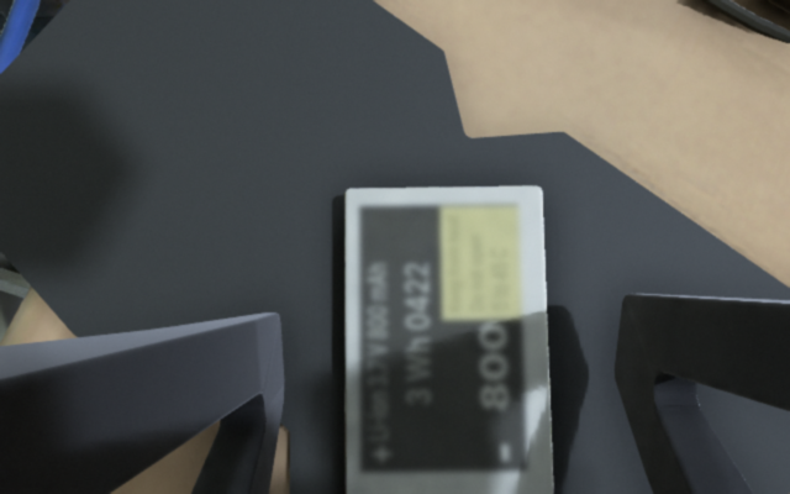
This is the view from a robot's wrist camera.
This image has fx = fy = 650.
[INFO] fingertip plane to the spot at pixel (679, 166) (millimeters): 24
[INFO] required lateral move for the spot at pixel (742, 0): right
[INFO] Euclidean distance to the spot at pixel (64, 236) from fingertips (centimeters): 7
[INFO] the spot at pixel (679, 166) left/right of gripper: right
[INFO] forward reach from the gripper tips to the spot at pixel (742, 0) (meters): 0.04
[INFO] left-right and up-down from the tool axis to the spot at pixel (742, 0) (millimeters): 56 right; 51 up
